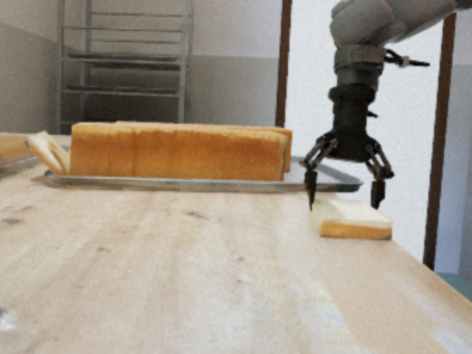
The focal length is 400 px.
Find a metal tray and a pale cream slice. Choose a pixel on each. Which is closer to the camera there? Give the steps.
Metal tray: at (297, 173), depth ≈ 99.9 cm
Pale cream slice: at (339, 221), depth ≈ 53.1 cm
Compare the depths: 53.1 < 99.9
Answer: pale cream slice
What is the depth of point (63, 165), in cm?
80.5
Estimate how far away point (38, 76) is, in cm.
211.5
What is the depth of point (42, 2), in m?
2.12
